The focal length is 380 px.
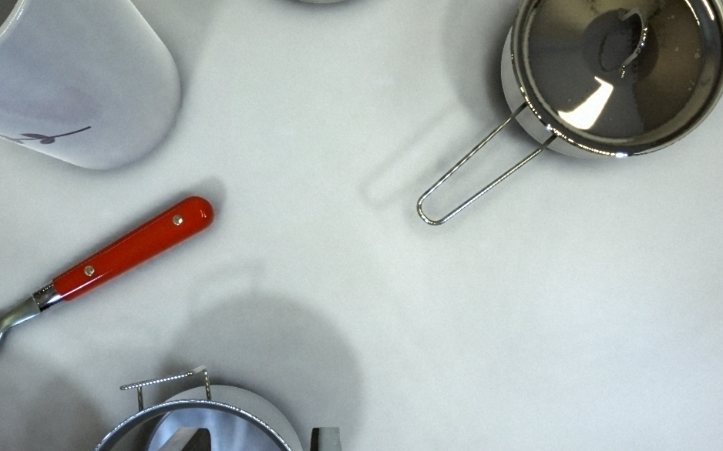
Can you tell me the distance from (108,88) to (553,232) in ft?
0.703

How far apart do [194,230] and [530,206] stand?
6.79 inches

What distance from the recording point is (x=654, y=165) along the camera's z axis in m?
0.216

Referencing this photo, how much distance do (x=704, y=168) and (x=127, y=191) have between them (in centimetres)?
30.2

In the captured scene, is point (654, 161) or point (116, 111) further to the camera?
point (654, 161)

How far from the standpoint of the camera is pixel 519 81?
0.184m

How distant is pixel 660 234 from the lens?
214mm

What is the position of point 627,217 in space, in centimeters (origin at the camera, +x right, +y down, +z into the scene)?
(13.6, -0.3, 21.3)

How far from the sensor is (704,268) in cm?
21.4

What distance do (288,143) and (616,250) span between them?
17.9cm

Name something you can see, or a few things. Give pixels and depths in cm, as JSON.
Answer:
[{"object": "small silver pan", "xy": [511, 98], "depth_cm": 20.1}]

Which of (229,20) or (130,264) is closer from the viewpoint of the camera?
(130,264)

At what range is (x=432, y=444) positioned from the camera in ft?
0.633

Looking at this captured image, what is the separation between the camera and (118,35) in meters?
0.136

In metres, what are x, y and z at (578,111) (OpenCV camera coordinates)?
(0.097, -0.051, 0.189)

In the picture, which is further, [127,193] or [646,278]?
[646,278]

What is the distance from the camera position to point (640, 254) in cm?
21.2

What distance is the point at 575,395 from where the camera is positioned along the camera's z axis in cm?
20.2
